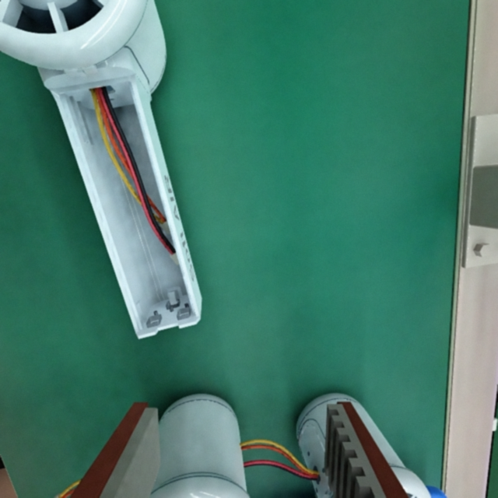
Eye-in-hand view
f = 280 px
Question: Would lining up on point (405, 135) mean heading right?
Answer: yes

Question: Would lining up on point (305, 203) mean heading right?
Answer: yes

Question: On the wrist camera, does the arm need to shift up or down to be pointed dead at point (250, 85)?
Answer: up

